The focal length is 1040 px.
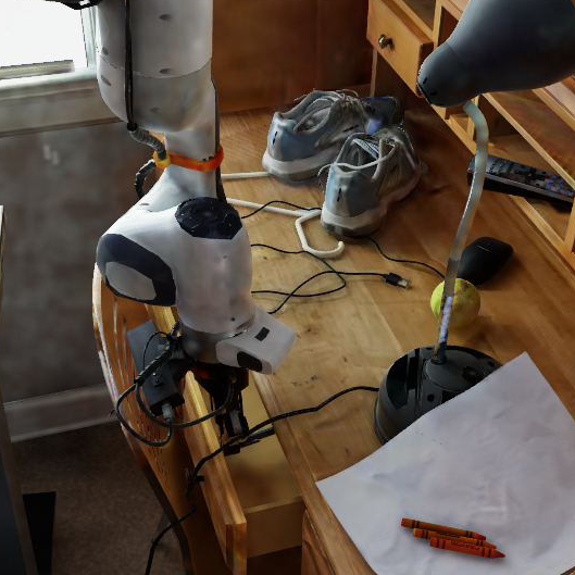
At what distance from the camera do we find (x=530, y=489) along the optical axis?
1.084 metres

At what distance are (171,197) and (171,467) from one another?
0.499m

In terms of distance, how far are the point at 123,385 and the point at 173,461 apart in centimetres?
32.7

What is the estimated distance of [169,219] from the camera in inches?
43.62

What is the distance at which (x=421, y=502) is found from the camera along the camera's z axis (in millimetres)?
1109

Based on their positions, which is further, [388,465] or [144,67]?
[388,465]

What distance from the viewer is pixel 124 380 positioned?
50.88 inches

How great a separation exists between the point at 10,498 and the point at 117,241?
49.5 cm

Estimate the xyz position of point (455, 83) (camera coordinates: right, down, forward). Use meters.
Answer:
(0.155, -0.187, 0.961)

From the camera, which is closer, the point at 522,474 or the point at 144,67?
the point at 144,67

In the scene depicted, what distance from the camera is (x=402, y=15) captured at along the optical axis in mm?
1555

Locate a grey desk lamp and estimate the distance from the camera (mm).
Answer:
(512, 33), 925 mm

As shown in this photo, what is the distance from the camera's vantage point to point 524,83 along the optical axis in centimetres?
95.8

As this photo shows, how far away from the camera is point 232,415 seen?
4.017ft

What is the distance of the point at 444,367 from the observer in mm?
1157

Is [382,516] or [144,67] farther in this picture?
[382,516]

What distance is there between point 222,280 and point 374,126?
2.127 ft

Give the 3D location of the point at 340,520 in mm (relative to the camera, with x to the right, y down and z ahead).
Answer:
(56, 246, 1095)
